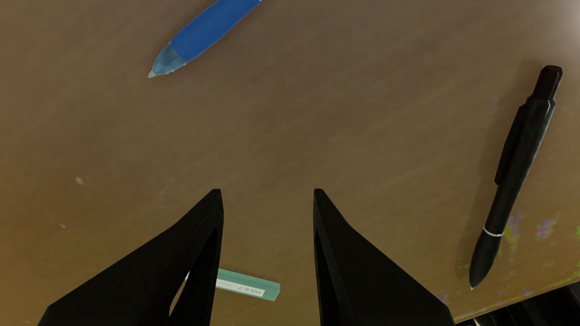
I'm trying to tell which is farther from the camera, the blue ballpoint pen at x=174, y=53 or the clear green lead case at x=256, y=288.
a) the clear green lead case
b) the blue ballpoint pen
a
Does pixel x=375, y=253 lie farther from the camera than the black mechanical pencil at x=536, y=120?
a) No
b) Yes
a
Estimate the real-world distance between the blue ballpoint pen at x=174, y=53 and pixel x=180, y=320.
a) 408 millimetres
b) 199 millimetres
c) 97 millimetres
c
